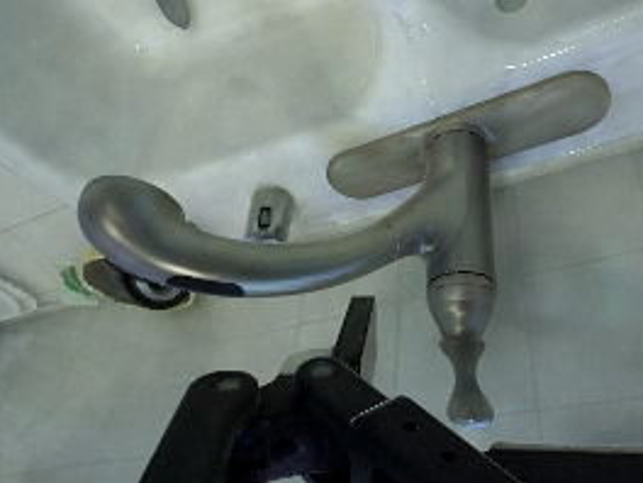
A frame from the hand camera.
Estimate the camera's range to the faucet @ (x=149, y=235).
About 30.5 cm.
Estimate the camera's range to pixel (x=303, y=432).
About 11.1 cm.
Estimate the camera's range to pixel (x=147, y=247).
About 30.5 cm.
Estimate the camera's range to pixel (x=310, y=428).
About 11.1 cm.
